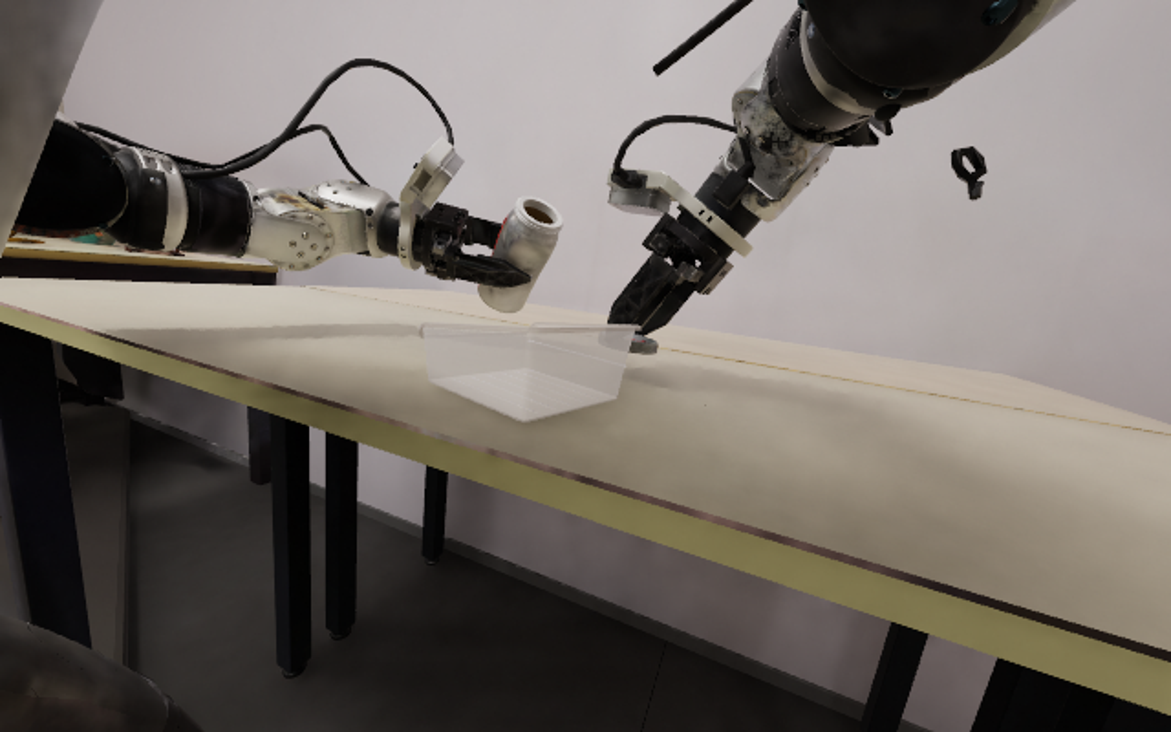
- the clear plastic box at (558,354)/the jar at (538,240) farther from lens: The jar
- longest side of the clear plastic box at (558,354): 121 millimetres
